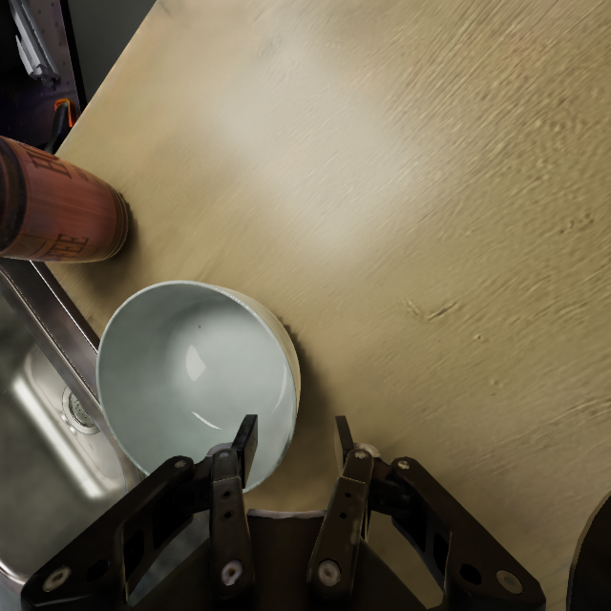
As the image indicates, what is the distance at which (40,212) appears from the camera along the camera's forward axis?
201 mm

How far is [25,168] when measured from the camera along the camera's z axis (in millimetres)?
193

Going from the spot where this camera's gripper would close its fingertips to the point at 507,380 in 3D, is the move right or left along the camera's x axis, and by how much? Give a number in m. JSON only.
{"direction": "right", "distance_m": 0.167}

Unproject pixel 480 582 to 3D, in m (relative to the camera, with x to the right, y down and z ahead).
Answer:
(0.048, 0.076, 0.073)

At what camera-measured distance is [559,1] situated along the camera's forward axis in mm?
179

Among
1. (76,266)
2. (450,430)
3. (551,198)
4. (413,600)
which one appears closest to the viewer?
(413,600)

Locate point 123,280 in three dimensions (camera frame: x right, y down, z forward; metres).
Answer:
(-0.200, -0.028, 0.290)

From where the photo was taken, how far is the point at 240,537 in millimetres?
79

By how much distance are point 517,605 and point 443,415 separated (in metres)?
0.172

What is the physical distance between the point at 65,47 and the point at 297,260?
46.2cm

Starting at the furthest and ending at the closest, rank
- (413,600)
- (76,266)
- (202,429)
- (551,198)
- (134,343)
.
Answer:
(76,266), (202,429), (134,343), (551,198), (413,600)

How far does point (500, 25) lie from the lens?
18.8 centimetres

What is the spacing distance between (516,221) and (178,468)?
0.266 m

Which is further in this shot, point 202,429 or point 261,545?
point 202,429

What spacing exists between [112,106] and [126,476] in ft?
1.368

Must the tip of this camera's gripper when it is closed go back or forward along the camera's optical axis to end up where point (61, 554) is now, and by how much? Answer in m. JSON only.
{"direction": "back", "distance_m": 0.094}

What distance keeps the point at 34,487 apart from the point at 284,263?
2.166 ft

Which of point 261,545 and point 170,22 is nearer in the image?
point 261,545

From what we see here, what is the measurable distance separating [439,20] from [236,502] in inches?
12.75

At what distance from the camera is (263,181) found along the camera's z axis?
241 millimetres

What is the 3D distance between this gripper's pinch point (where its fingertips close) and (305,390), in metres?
0.081

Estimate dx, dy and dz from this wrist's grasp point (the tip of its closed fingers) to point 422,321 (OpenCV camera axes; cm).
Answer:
(10.4, -6.6, 4.9)

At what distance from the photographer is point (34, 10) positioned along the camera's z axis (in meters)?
0.366

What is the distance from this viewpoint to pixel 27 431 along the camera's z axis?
20.84 inches

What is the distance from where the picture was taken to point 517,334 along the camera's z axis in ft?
0.673

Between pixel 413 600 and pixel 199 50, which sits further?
pixel 199 50

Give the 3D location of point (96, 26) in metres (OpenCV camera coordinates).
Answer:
(-0.284, -0.380, 0.359)
